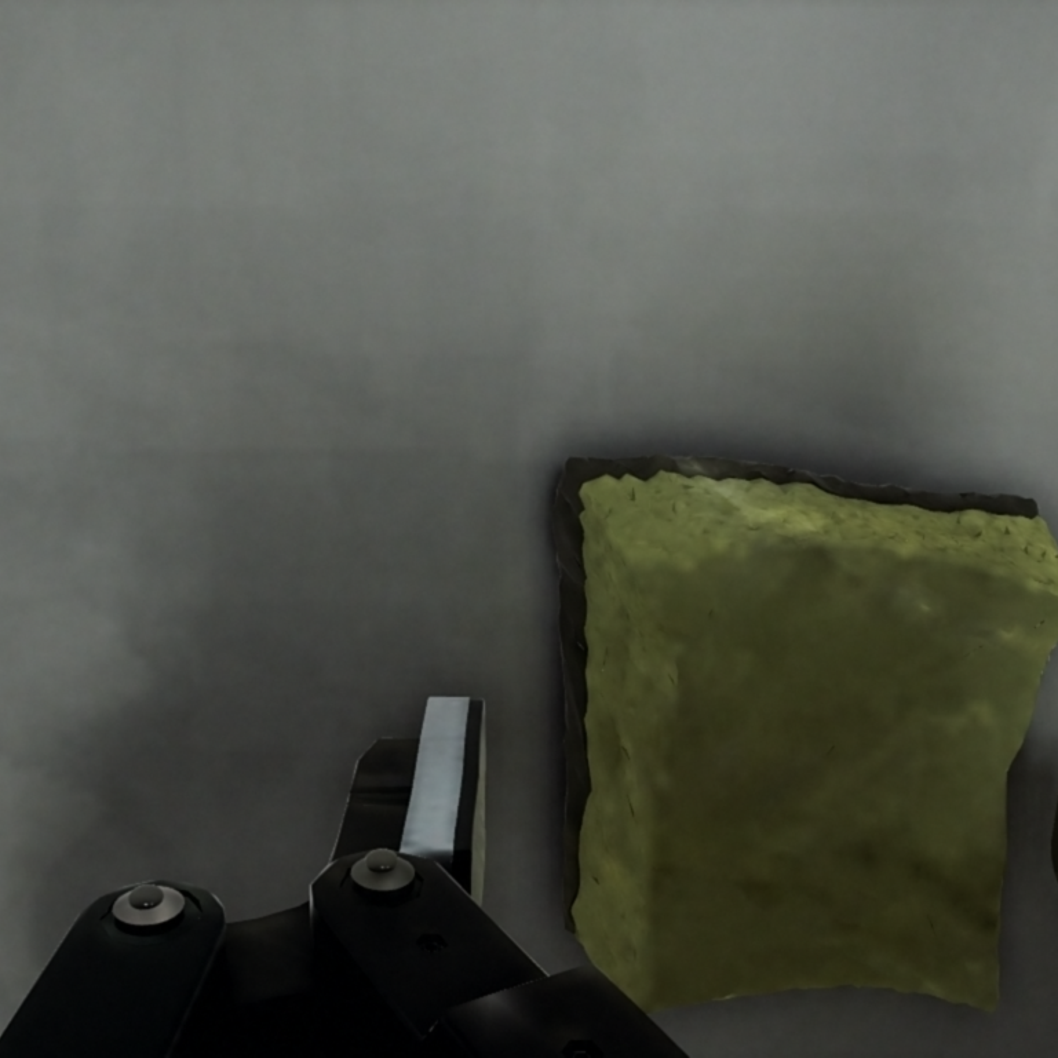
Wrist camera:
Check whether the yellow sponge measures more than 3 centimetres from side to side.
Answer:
yes
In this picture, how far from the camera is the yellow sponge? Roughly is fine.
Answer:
15 centimetres
